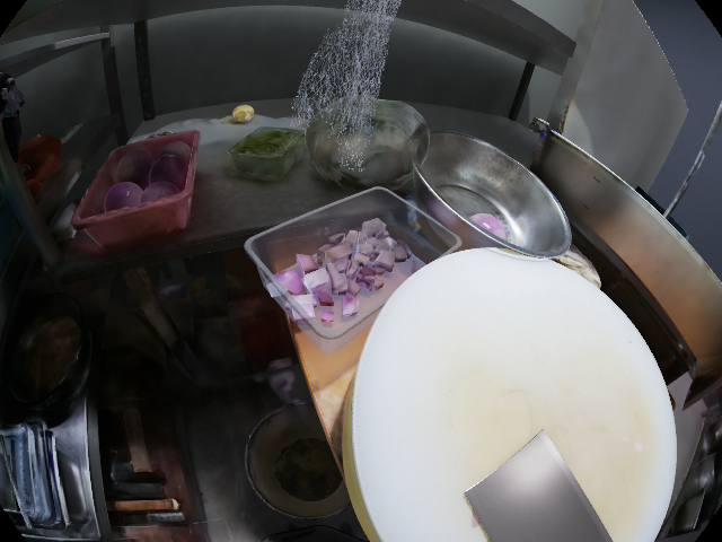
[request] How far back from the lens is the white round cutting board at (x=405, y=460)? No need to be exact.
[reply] 0.17 m
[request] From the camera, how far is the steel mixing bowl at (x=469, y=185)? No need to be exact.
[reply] 0.58 m
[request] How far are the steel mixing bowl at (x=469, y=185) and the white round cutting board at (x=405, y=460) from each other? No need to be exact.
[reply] 0.55 m
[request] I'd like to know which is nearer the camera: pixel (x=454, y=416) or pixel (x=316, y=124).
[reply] Pixel (x=454, y=416)
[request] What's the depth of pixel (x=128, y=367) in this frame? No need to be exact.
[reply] 0.63 m
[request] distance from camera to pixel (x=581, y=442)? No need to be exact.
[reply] 0.18 m
